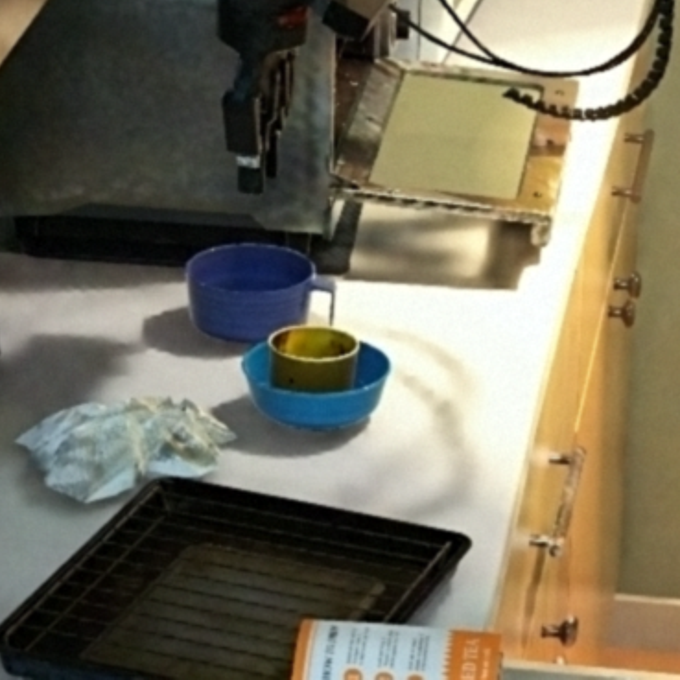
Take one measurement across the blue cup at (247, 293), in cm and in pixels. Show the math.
True size: about 12.3 cm
Edges: (187, 293), (337, 293)
Size in the image = 337 - 187 = 150 px
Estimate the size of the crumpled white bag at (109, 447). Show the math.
True size: about 15.4 cm
Edges: (27, 467), (218, 422)
Size in the image = sqrt((218 - 27)^2 + (467 - 422)^2) = 196 px
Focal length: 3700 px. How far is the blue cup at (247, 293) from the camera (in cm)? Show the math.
Depth = focal length * true size / size in the image = 3700 * 12.3 / 150 = 303.4 cm
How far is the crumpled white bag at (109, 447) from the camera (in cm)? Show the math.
Depth = focal length * true size / size in the image = 3700 * 15.4 / 196 = 290.7 cm
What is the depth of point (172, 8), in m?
3.131
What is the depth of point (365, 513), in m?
2.773
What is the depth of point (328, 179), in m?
3.177
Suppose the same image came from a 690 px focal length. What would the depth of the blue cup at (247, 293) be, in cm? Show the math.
Depth = focal length * true size / size in the image = 690 * 12.3 / 150 = 56.6 cm
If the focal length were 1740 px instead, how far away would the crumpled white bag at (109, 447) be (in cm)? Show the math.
Depth = focal length * true size / size in the image = 1740 * 15.4 / 196 = 136.7 cm
